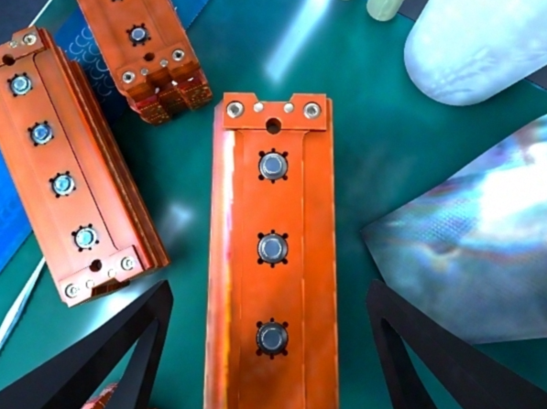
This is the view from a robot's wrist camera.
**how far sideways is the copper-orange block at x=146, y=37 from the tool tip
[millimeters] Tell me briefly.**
Maybe 89 millimeters left.

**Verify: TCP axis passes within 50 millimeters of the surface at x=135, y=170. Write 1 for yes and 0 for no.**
0

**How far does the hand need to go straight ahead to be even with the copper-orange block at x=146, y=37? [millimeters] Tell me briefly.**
About 146 millimeters.

